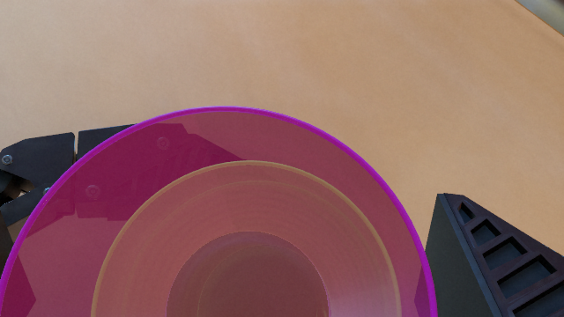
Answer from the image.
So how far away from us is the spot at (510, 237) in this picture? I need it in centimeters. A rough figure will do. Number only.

7

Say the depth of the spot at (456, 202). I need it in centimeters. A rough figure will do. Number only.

8

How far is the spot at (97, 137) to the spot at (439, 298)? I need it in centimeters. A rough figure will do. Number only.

12

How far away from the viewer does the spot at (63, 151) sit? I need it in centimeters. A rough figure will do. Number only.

15

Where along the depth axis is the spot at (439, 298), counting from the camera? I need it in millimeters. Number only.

82

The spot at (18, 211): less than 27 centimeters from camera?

yes

